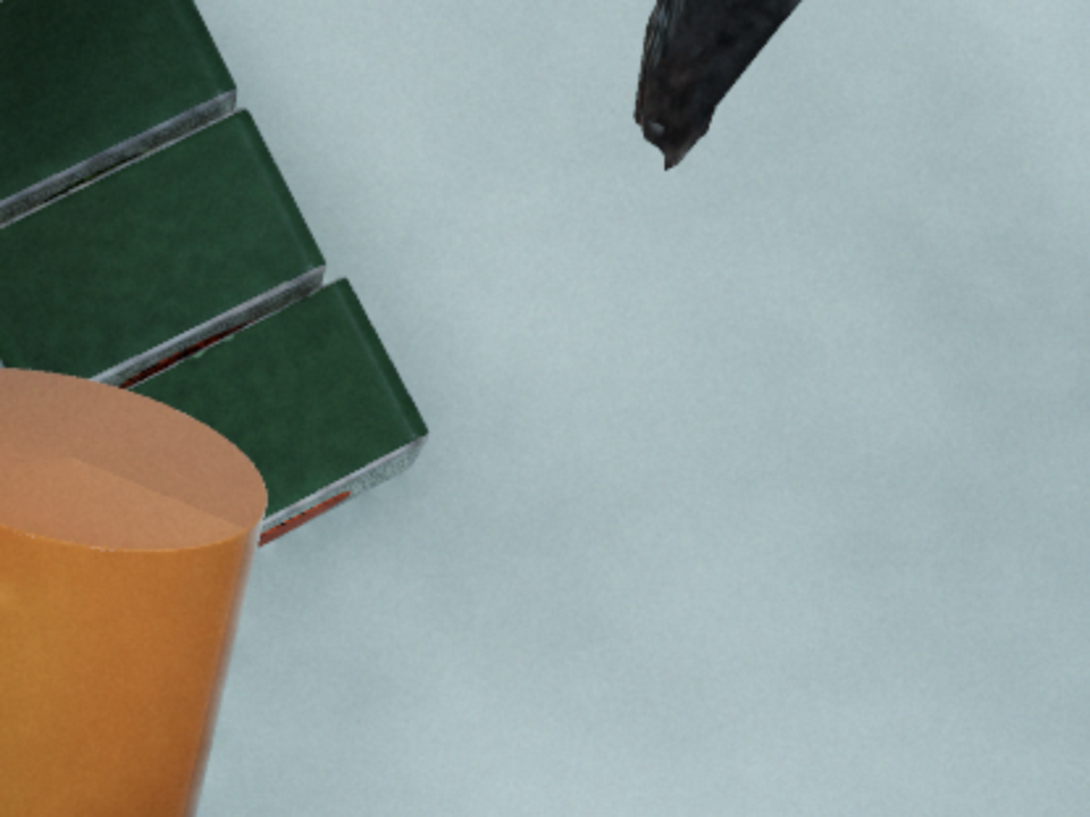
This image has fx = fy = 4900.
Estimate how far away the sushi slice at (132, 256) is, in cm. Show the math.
Real size ≈ 2.2 cm
Edge pixels: (93, 178), (181, 354)
Apparent size = √((181 − 93)² + (354 − 178)²) = 197 px
Distance = focal length × real size ÷ apparent size = 4900 × 2.2 ÷ 197 = 54.7 cm
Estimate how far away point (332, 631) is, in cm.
58.0
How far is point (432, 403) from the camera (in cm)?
58.5
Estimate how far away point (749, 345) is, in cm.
58.8
